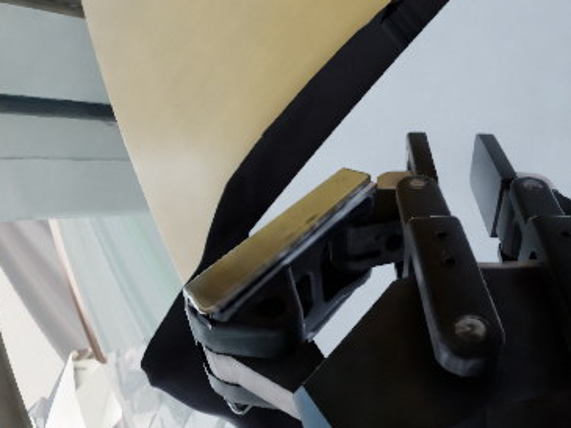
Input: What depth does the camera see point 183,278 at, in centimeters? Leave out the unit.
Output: 38.5
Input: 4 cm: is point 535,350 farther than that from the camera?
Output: Yep
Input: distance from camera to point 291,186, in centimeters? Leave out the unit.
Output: 27.0
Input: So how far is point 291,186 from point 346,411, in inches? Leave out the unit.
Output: 8.1
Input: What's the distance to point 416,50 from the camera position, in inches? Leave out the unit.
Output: 8.3
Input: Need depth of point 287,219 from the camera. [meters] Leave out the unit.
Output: 0.105
